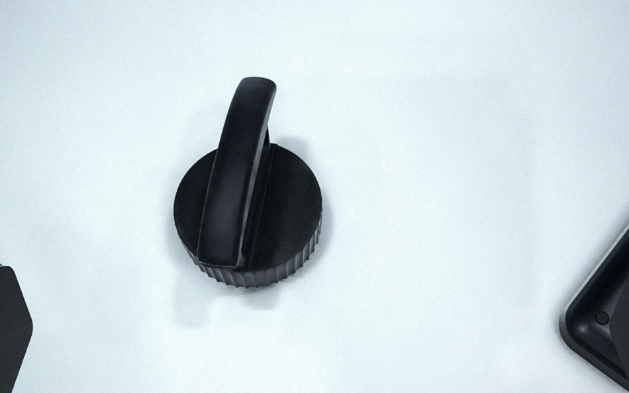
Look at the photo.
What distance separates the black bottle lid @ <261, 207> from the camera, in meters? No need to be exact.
0.34 meters from the camera.
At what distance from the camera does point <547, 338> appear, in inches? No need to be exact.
The camera is 13 inches from point <547, 338>.
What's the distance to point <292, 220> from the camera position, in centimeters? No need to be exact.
It's roughly 34 centimeters from the lens.
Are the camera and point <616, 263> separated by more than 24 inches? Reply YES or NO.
NO
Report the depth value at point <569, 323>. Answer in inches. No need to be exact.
It's about 13 inches away.
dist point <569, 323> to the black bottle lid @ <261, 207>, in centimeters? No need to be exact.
My estimate is 14 centimeters.
